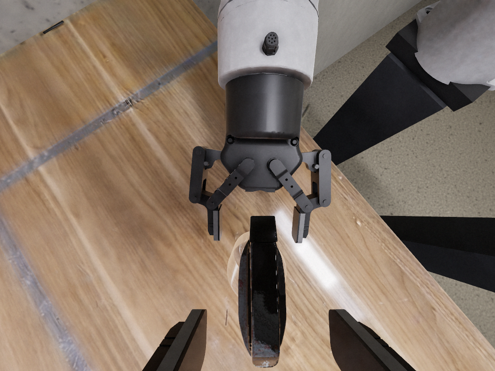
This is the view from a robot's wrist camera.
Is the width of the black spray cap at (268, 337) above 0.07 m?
nope
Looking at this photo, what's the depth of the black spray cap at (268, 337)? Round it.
0.09 m
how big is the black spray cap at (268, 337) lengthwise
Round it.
0.08 m
